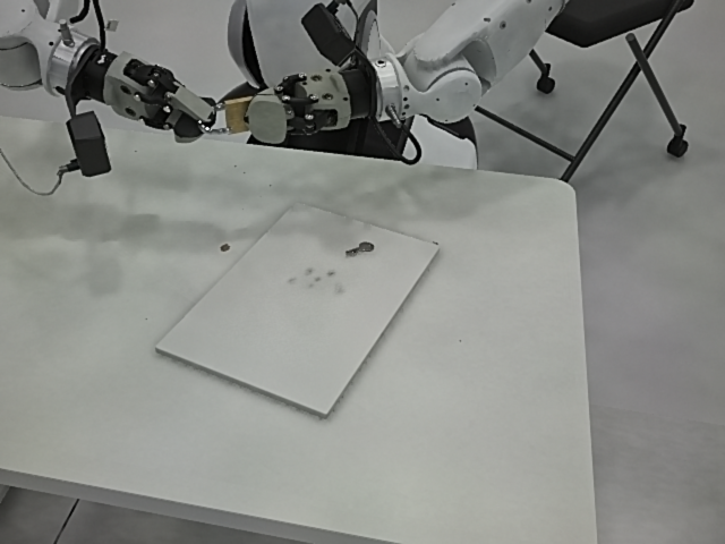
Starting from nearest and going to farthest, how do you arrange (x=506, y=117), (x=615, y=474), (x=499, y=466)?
(x=499, y=466)
(x=615, y=474)
(x=506, y=117)

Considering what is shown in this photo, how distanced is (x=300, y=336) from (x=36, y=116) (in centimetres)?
190.9

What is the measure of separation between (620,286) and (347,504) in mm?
1371

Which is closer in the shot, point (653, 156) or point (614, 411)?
point (614, 411)

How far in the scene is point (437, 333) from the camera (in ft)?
2.926

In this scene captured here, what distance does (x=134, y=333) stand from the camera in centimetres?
87.7

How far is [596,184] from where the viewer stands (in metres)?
2.272

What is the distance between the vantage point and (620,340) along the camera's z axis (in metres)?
1.788

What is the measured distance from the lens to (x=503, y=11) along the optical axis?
38.76 inches

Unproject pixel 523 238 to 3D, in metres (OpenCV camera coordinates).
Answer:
(0.202, -0.042, 1.032)

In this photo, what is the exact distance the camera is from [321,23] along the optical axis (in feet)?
2.915

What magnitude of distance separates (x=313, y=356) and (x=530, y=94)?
2035mm

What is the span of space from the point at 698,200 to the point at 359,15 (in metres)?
1.317

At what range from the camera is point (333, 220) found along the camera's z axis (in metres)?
1.034

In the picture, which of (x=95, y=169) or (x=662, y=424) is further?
(x=662, y=424)

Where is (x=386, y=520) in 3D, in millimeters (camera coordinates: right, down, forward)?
(21, 213, 708)

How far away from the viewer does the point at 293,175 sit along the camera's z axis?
112.8cm
